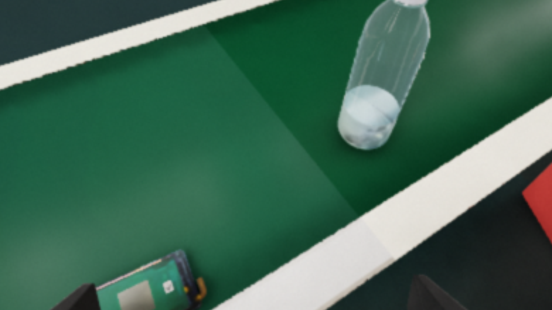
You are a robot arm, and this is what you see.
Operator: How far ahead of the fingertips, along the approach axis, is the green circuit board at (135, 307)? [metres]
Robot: About 0.157 metres.
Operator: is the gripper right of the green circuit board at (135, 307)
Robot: Yes.
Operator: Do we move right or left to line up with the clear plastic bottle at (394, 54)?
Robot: That's right.
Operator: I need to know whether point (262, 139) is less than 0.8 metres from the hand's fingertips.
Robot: Yes.
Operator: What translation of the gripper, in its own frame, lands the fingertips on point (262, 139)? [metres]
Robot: Move the gripper 0.001 metres right, 0.137 metres down and 0.341 metres forward.
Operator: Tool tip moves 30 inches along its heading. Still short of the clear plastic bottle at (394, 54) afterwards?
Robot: No.
